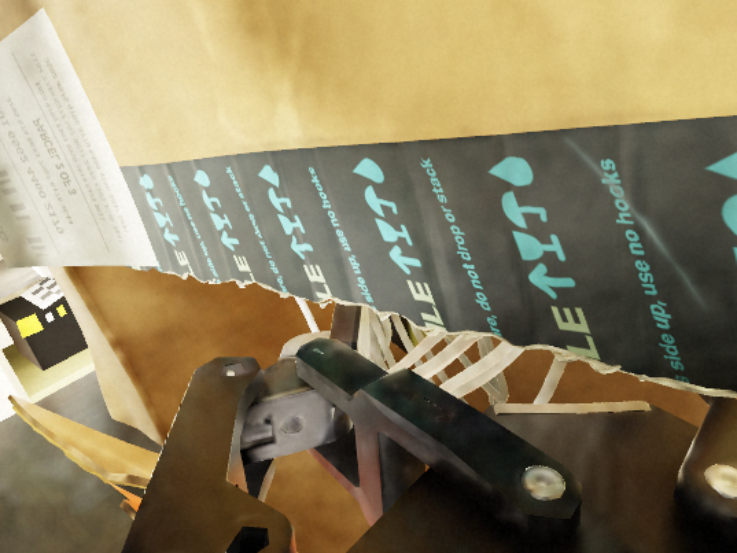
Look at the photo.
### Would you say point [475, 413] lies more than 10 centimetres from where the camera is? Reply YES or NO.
NO

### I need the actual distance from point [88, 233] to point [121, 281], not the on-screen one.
10.9 centimetres

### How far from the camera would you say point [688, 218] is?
6.3 centimetres

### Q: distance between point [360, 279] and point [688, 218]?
6.7 centimetres

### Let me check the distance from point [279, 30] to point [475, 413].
7.9 centimetres

